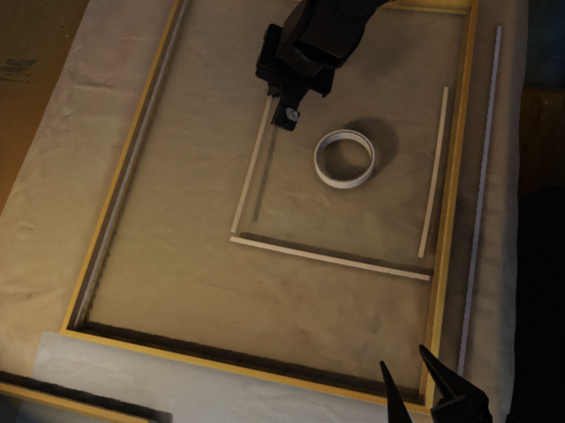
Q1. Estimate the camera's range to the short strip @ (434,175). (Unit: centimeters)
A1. 73.5

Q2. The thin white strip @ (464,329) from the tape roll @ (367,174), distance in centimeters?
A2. 22.9

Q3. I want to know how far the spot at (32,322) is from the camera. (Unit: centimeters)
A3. 74.6

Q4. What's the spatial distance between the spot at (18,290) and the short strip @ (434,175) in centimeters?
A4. 58.7

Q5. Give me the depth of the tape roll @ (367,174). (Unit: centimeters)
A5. 73.6

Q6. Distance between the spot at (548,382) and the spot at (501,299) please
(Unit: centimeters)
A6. 64.9

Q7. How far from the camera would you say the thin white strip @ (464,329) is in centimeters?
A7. 66.8

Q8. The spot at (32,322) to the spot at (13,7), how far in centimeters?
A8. 56.3

